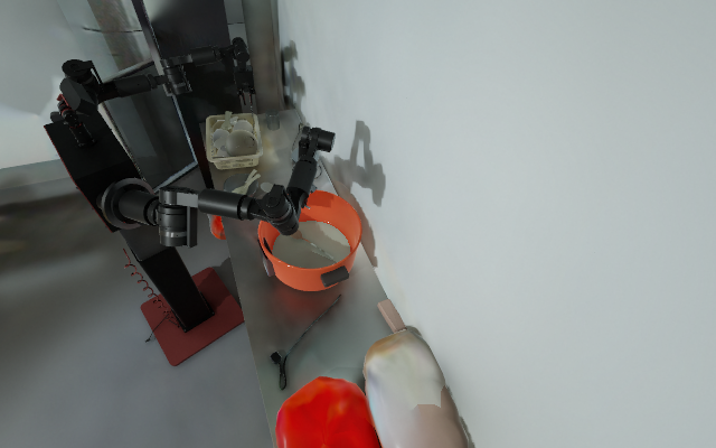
Out of the cream draining basket located at <209, 120> and the power cord located at <274, 358>, which is closer in?
The power cord.
Check the photo: how much farther is the orange round container located at <345, 232> than the spot at pixel <699, 179>?
1.278 m.
Need the closer of the spot at pixel <462, 286> and the spot at pixel <131, 90> to the camera.
The spot at pixel <462, 286>.
Check whether the distance from the camera to the spot at pixel <530, 90> is below 1.3 m. Reply YES or NO.
YES.
How far does the spot at pixel <582, 383> lie from the point of view of this shot?
0.680 m.
Identify the one closer to the camera: the spot at pixel <700, 110> or the spot at pixel <109, 426>.
The spot at pixel <700, 110>.
How far is the orange round container located at <345, 232> from the power cord located at <274, 358>?
0.636 m.
